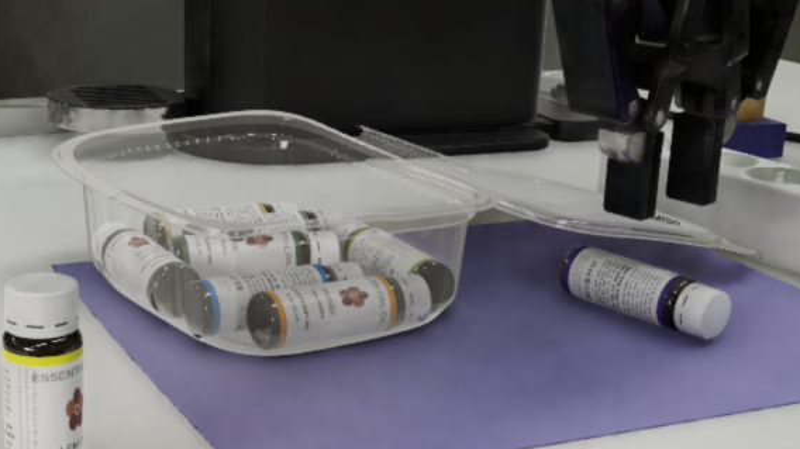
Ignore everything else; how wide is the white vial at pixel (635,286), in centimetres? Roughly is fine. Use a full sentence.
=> From the image, the width of the white vial at pixel (635,286) is estimated at 2cm.
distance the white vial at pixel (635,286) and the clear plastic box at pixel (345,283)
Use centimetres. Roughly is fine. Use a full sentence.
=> The distance separating the white vial at pixel (635,286) and the clear plastic box at pixel (345,283) is roughly 14cm.
